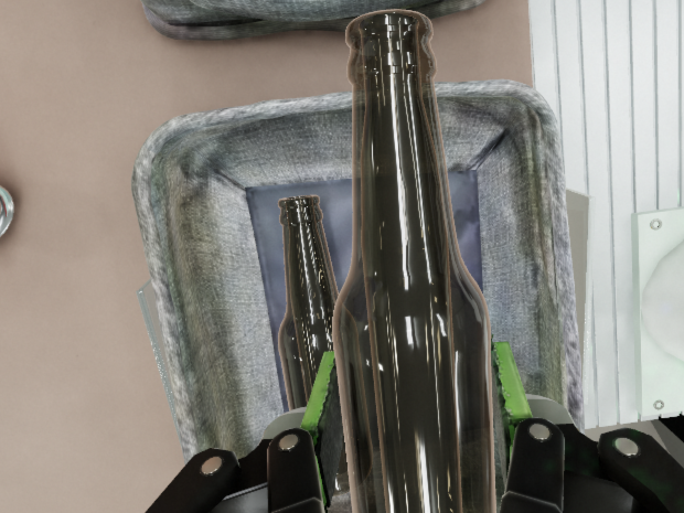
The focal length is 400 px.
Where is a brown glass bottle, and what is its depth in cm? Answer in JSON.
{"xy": [440, 457], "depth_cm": 11.6}
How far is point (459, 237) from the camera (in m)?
0.29
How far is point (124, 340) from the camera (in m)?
0.30
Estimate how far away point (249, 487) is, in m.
0.10
